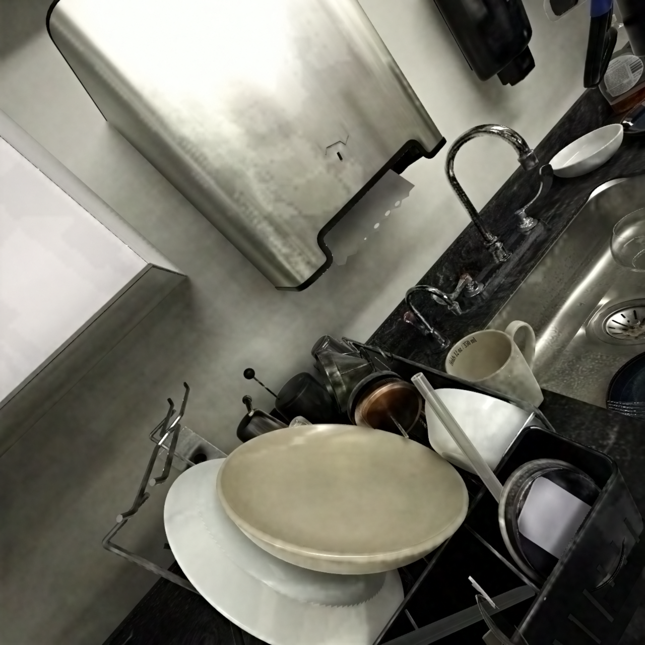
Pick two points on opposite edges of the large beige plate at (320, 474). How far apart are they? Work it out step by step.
Actual size ≈ 20.0 cm
Edges: (218, 499), (468, 499)
Size in pixels = 468 - 218 = 250 px
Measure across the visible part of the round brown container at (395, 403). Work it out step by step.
Actual size ≈ 9.9 cm
Edges: (351, 392), (420, 410)
Size in pixels = √((420 - 351)² + (410 - 392)²) = 71 px
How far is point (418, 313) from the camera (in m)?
0.60
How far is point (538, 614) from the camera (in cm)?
17.5
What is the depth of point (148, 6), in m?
0.31
